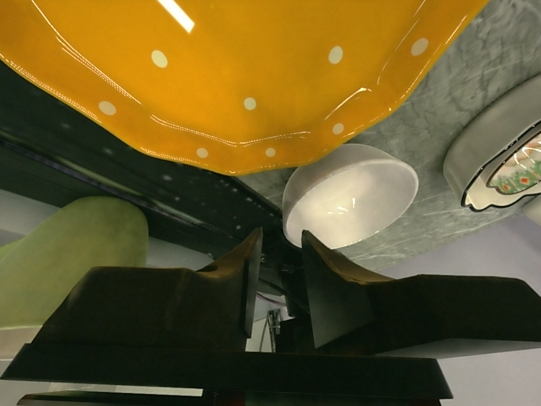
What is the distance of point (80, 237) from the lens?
125mm

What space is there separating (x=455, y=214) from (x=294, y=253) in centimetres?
27.9

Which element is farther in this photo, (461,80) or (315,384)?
(461,80)

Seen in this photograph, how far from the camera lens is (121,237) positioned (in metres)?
0.142

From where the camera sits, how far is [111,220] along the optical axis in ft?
0.475

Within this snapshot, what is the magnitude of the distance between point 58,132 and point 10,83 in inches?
1.12

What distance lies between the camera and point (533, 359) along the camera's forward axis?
1.004 feet

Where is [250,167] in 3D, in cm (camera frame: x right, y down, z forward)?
(-1.3, -2.3, 11.9)

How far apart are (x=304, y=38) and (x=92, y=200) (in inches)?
7.46

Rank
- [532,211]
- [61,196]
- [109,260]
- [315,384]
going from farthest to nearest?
[532,211], [61,196], [109,260], [315,384]

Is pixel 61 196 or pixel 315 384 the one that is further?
pixel 61 196

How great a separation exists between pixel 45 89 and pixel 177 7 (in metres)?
0.066

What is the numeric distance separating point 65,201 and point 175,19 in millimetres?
174

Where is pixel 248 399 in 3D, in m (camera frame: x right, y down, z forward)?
(-0.003, 0.025, 0.024)

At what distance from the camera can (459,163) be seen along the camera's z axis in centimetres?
17.5

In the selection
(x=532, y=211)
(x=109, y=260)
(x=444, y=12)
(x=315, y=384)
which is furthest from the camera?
(x=532, y=211)

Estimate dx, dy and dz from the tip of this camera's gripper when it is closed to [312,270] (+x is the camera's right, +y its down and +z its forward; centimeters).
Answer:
(1.6, 2.1, -3.4)

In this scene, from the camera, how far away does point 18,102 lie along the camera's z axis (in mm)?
109

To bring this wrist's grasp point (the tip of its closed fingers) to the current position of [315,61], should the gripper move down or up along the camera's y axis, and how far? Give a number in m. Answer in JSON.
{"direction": "up", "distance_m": 0.089}

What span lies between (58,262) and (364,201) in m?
0.245

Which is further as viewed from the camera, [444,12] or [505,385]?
[505,385]

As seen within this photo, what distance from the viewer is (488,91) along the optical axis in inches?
6.04

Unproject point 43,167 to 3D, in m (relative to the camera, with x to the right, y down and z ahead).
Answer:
(-0.167, -0.026, 0.137)

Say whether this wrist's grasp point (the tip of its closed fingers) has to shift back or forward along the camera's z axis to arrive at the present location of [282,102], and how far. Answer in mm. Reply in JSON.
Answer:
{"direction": "back", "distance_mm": 37}

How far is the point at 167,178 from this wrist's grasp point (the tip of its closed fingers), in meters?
0.108

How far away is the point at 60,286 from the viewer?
0.104 meters

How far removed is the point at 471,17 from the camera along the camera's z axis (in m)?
0.074
